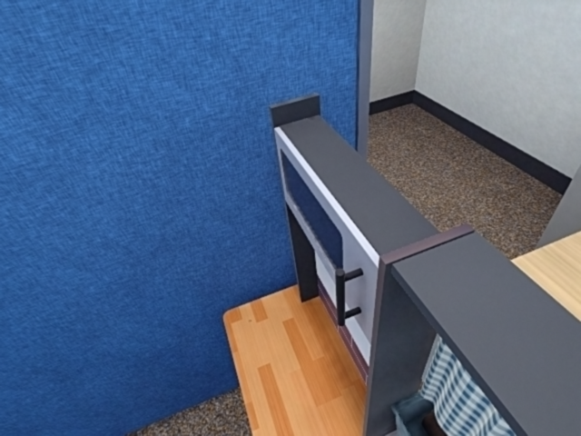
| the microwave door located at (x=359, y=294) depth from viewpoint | 40.3 cm |
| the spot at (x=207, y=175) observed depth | 66.2 cm |
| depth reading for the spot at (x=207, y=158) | 63.9 cm |
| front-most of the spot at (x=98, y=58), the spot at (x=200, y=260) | The spot at (x=98, y=58) |
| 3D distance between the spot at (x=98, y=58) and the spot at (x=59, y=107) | 9.5 cm |
